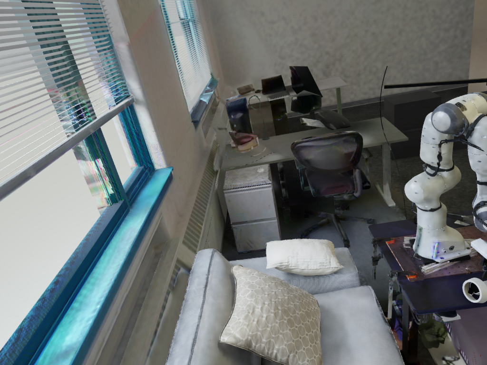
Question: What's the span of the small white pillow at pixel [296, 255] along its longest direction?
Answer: 0.38 metres.

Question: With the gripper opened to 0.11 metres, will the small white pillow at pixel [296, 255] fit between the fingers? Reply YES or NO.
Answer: NO.

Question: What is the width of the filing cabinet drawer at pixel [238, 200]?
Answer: 0.38 metres.

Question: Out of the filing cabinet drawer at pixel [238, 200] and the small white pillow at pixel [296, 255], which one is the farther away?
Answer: The filing cabinet drawer.

